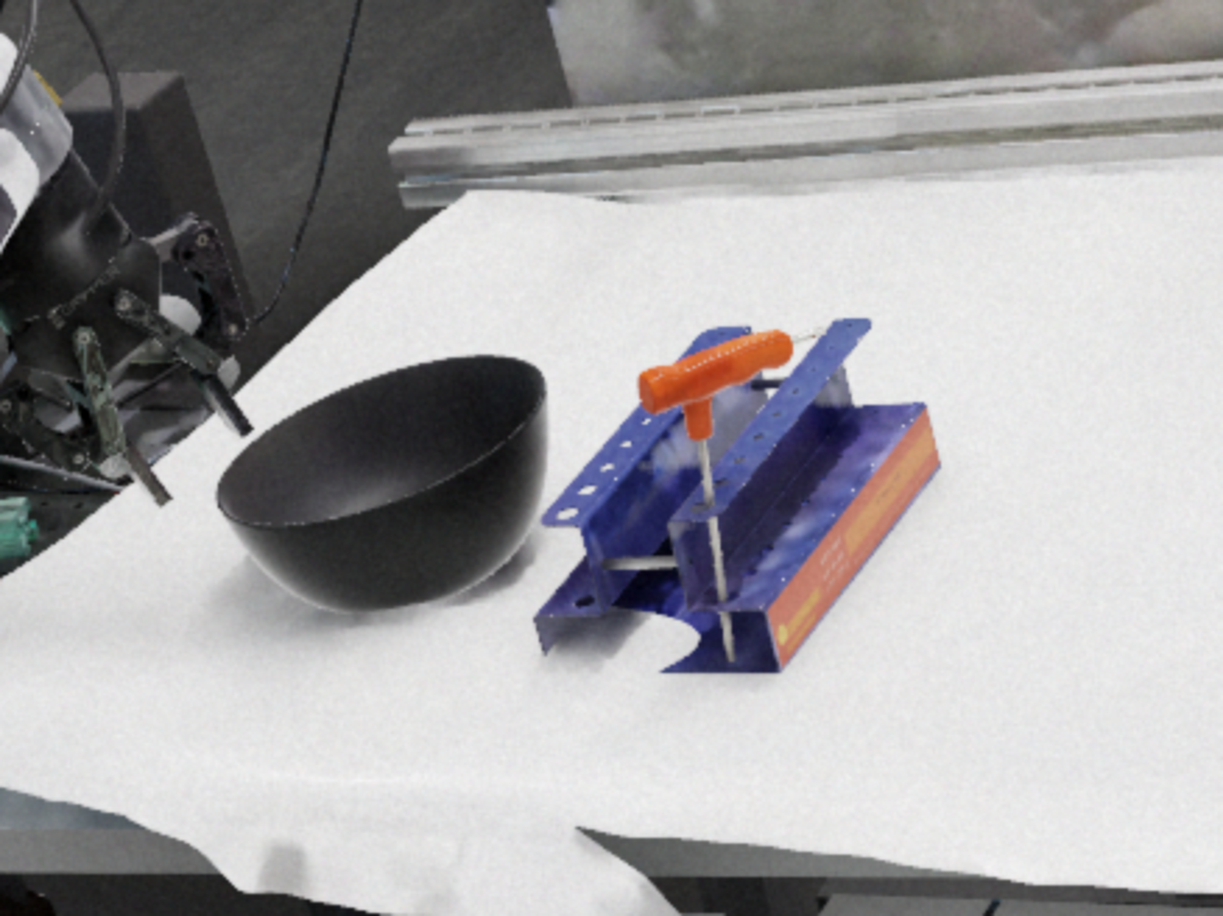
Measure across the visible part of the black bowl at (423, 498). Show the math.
Physical span ≈ 15.7 cm
Opposite edges: (240, 544), (549, 440)
Span in the image = √((549 - 240)² + (544 - 440)²) = 326 px
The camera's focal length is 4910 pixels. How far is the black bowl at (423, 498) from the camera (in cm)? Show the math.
Depth = focal length × physical span / span in the image = 4910 × 15.7 / 326 = 236.5 cm
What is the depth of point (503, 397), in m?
2.436
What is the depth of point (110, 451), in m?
2.331
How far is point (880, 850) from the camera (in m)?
2.036
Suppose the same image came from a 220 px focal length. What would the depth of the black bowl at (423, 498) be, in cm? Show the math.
Depth = focal length × physical span / span in the image = 220 × 15.7 / 326 = 10.6 cm
